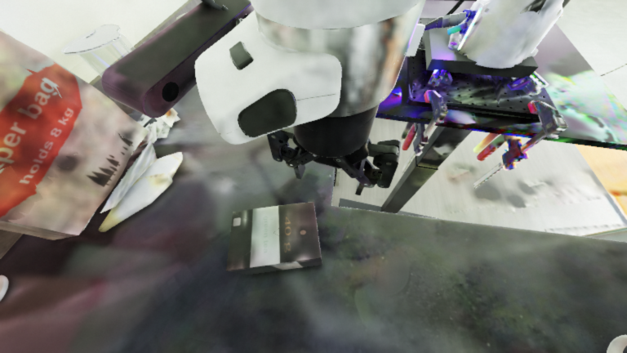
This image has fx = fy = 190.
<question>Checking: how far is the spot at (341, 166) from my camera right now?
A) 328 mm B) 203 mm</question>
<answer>B</answer>
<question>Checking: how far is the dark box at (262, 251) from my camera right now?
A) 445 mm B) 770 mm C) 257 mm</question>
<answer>C</answer>
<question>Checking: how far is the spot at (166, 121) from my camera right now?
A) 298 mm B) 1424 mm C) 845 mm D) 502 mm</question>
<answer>D</answer>
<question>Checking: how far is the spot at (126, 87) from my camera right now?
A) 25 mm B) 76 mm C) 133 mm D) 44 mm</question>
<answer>C</answer>
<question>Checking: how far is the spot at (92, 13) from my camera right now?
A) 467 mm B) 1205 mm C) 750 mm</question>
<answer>A</answer>
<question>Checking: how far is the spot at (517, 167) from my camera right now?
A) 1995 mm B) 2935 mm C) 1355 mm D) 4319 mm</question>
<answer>C</answer>
